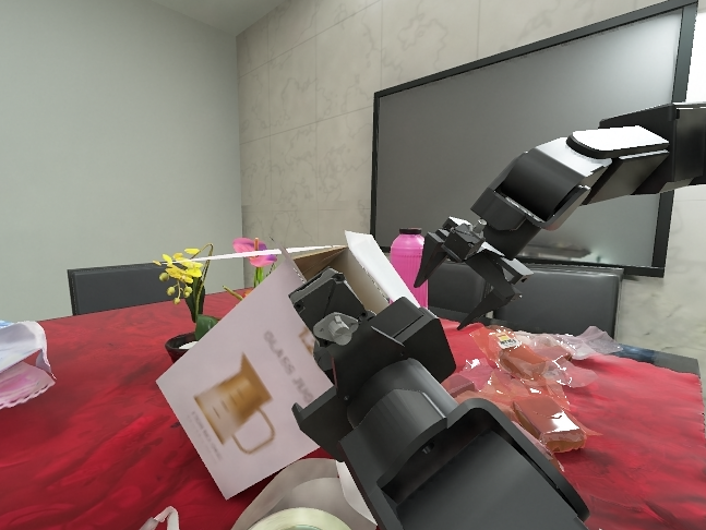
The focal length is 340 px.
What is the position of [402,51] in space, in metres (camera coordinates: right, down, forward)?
(0.278, -1.229, 1.960)

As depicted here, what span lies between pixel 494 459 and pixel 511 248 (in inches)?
10.39

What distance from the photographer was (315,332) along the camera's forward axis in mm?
144

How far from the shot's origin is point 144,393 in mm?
615

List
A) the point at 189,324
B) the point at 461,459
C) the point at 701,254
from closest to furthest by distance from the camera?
the point at 461,459
the point at 189,324
the point at 701,254

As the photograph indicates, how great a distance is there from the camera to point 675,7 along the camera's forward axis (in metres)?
1.210

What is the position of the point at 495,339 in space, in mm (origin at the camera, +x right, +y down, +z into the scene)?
(308, 162, 748)

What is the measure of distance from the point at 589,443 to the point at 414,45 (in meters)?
2.044

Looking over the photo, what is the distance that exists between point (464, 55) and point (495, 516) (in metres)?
2.032

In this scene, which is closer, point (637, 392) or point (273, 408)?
point (273, 408)

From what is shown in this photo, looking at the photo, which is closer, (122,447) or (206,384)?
(206,384)

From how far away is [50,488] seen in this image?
1.286ft

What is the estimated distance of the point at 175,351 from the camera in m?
0.639

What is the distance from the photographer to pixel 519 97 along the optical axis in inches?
61.91

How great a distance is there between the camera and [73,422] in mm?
522

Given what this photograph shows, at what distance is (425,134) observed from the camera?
1.906 metres

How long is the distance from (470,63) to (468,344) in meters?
1.466

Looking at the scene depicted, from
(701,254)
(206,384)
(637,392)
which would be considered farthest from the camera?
(701,254)

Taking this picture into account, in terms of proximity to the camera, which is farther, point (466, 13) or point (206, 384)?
point (466, 13)

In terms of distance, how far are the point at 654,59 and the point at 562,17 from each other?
0.401 m

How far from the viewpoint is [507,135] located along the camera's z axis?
1.622m

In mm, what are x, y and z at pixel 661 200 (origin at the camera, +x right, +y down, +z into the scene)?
(1131, -238, 1283)

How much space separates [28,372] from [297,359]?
0.410 metres
